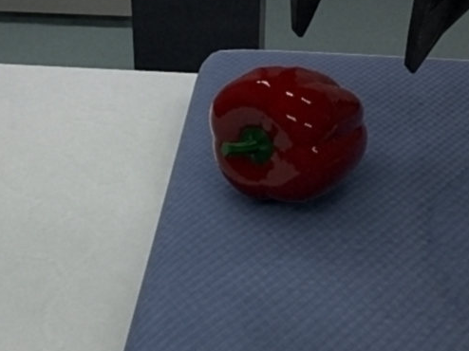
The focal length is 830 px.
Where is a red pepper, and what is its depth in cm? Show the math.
Pixel: (260, 154)
Edges: (212, 134), (367, 134)
Size in pixels = 367 - 212 = 155 px
Actual size ~ 8.7 cm
Distance from the camera = focal length * actual size / size in pixels = 830 * 8.7 / 155 = 46.6 cm
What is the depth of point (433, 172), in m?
0.495
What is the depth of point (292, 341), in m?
0.378
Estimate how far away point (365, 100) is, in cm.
57.3
